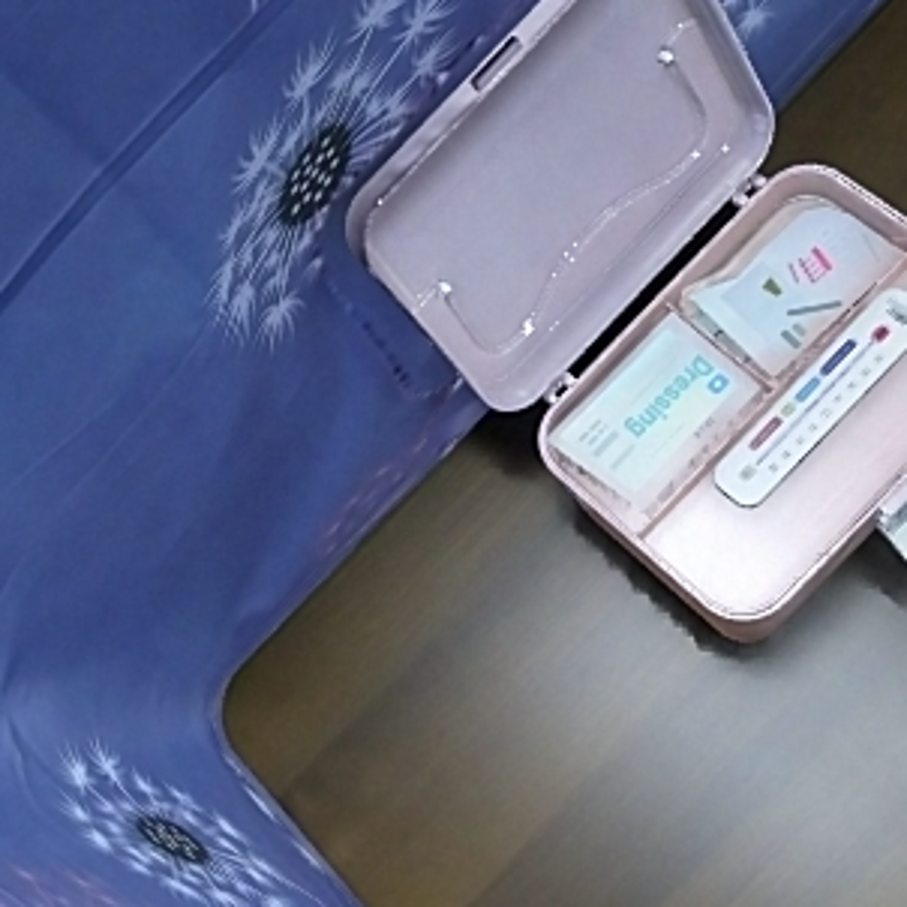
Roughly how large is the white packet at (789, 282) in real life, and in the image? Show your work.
Physical span ≈ 9.4 cm
Edge pixels: (730, 337), (858, 219)
Span in the image = √((858 − 730)² + (337 − 219)²) = 174 px
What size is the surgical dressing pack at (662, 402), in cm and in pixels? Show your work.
Physical span ≈ 9.5 cm
Edge pixels: (595, 474), (714, 348)
Span in the image = √((714 − 595)² + (474 − 348)²) = 173 px
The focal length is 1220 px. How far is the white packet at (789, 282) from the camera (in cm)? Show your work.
Distance from the camera = focal length × physical span / span in the image = 1220 × 9.4 / 174 = 65.9 cm
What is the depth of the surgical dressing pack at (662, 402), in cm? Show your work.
Distance from the camera = focal length × physical span / span in the image = 1220 × 9.5 / 173 = 67.0 cm
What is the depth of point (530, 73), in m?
0.61
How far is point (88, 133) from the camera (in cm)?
41.1
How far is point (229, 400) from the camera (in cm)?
60.2
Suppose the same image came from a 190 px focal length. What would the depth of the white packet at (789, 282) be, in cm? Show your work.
Distance from the camera = focal length × physical span / span in the image = 190 × 9.4 / 174 = 10.3 cm
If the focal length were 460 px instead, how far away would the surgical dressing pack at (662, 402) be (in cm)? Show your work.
Distance from the camera = focal length × physical span / span in the image = 460 × 9.5 / 173 = 25.3 cm
